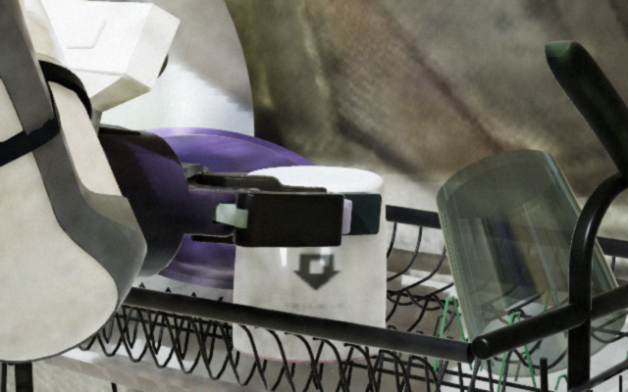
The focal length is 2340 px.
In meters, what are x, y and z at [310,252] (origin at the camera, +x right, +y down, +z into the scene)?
(-0.002, 0.030, 1.229)

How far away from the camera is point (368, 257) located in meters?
1.24

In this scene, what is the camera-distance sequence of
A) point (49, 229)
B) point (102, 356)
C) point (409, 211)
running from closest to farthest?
point (49, 229) < point (102, 356) < point (409, 211)

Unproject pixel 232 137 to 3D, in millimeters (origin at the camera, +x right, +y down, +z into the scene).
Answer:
(-51, -36, 1463)

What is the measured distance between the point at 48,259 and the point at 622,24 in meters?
0.51

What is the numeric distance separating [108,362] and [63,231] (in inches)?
15.16

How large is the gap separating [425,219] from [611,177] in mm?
264

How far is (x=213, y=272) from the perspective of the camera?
129.6 centimetres

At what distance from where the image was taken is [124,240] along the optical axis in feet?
3.20

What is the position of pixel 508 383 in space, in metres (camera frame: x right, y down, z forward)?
(0.100, 0.096, 1.202)

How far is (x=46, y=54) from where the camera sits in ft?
3.32

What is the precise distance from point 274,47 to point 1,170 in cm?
65.7

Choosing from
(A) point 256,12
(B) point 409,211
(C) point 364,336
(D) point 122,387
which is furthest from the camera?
(D) point 122,387

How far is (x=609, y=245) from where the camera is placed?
4.368ft

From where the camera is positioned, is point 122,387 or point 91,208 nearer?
point 91,208

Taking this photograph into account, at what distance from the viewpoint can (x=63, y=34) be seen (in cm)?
115.0

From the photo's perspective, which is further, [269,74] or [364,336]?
[269,74]

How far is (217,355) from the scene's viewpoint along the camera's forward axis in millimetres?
1384

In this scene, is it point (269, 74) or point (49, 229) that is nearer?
point (49, 229)

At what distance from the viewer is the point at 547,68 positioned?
1.39 m

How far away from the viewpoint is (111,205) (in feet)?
3.19

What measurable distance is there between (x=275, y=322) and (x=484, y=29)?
0.32m

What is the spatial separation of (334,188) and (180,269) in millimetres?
115
